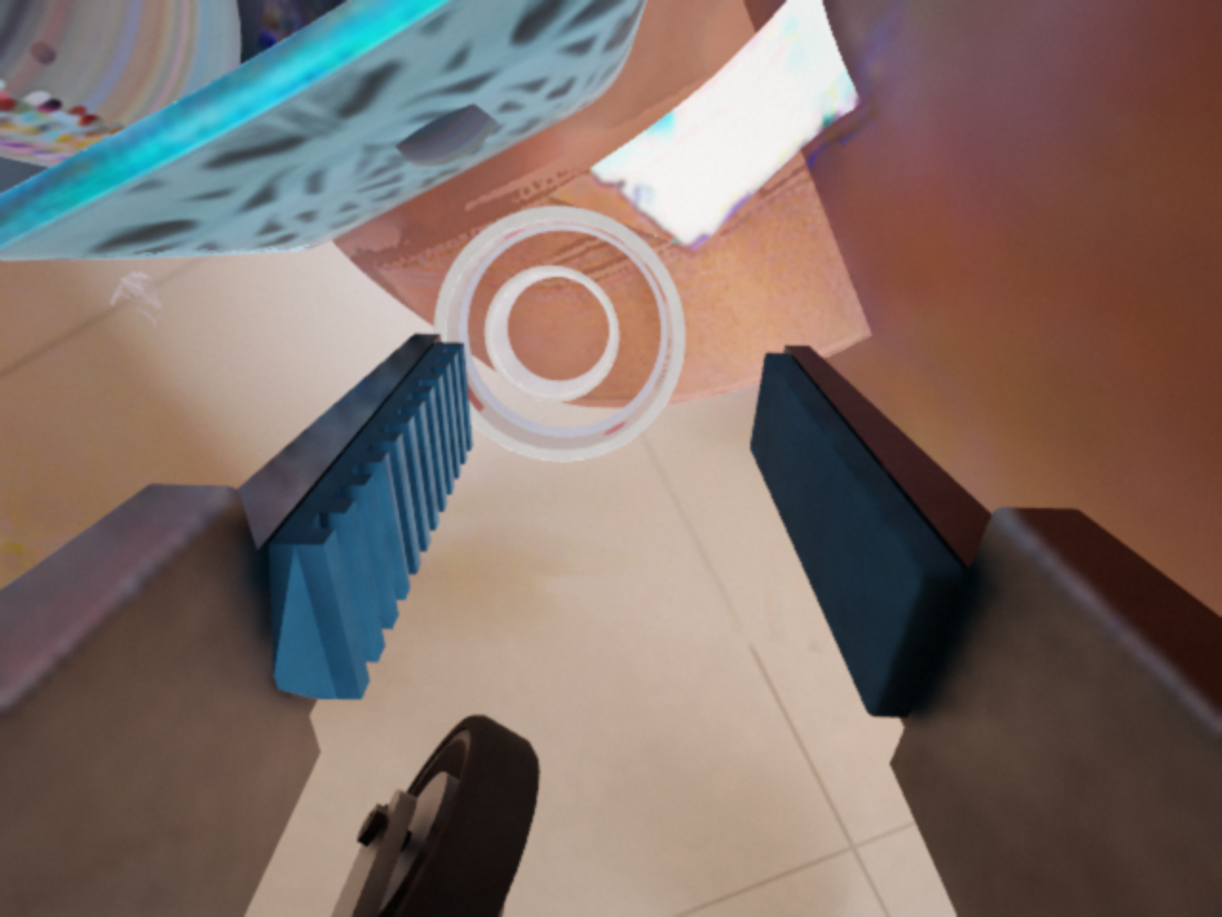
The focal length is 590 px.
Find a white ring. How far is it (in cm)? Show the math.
Position in the image: (564, 392)
Opposite edges: (551, 266), (551, 403)
Span in the image = 403 - 266 = 137 px
Physical span: about 4.5 cm
Depth = focal length * physical span / span in the image = 590 * 4.5 / 137 = 19.4 cm
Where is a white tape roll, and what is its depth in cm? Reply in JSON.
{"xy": [545, 214], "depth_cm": 18.4}
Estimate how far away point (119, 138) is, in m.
0.08
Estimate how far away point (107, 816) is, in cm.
2.9
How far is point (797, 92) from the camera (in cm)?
17.1
